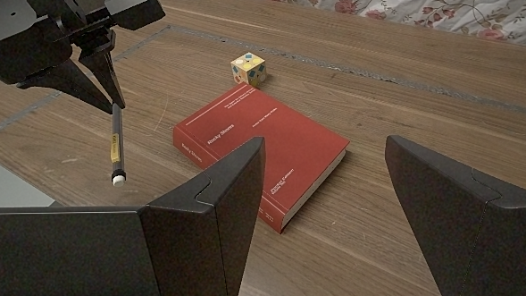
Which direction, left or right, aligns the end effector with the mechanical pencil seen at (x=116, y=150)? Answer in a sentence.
To center on the mechanical pencil seen at (x=116, y=150), the arm must translate left.
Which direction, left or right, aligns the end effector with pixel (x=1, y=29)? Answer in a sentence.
To center on pixel (x=1, y=29), the arm must translate left.
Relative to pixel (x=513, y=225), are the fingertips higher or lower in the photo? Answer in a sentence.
In the photo, the fingertips appear higher than pixel (x=513, y=225).
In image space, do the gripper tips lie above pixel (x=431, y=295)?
Yes.
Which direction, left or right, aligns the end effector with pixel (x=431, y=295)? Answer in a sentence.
To center on pixel (x=431, y=295), the arm must translate right.
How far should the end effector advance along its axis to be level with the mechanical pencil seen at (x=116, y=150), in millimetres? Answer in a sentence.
Along the tool axis, the mechanical pencil seen at (x=116, y=150) sits beyond the tool tip by 115 mm.
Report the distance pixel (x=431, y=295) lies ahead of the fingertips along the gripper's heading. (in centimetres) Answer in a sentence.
The remaining forward travel before the fingers are even with pixel (x=431, y=295) is 11.4 cm.
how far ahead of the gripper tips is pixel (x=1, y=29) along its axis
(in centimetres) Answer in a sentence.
Along the tool axis, pixel (x=1, y=29) sits beyond the tool tip by 9.0 cm.
